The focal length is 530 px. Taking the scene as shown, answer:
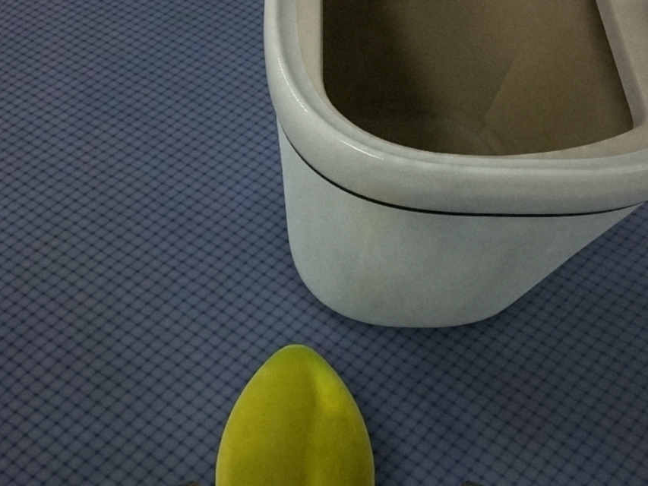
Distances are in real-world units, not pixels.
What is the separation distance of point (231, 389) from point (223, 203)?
0.299 feet

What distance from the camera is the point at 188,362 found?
229 millimetres

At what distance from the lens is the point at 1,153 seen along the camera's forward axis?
10.68 inches

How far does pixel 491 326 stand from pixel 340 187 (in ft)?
0.457

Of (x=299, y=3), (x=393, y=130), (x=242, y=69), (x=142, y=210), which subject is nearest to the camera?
(x=299, y=3)

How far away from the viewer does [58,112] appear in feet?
0.929

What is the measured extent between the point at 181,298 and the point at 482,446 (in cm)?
14.5

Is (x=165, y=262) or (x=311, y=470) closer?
(x=311, y=470)

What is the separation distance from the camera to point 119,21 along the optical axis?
1.026ft

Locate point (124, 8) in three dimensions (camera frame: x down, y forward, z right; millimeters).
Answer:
(-142, 317, -121)

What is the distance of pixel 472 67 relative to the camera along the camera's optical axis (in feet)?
0.826

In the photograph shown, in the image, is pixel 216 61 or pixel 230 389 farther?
pixel 216 61

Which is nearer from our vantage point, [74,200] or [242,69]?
[74,200]

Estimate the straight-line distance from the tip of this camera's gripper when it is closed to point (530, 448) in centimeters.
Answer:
10.9

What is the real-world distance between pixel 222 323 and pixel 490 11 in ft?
0.581

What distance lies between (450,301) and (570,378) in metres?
0.078

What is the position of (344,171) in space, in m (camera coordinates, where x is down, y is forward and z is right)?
(-0.017, 0.125, 0.005)

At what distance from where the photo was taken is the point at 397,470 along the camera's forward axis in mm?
214

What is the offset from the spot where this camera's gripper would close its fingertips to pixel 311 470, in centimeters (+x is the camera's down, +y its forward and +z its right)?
(-0.1, 1.2, -0.6)

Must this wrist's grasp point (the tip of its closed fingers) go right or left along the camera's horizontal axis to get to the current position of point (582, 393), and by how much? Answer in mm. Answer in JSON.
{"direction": "right", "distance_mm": 110}

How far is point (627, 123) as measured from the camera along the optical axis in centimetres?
17.6

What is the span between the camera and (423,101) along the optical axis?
277 mm

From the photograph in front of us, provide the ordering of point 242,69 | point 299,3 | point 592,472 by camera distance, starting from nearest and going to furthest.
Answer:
point 299,3 < point 592,472 < point 242,69

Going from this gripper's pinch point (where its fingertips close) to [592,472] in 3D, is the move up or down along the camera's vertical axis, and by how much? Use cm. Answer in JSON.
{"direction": "down", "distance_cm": 2.2}

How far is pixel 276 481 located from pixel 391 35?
0.189 metres

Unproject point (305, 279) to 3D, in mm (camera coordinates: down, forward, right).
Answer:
(16, 230, -8)

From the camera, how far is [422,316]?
0.711ft
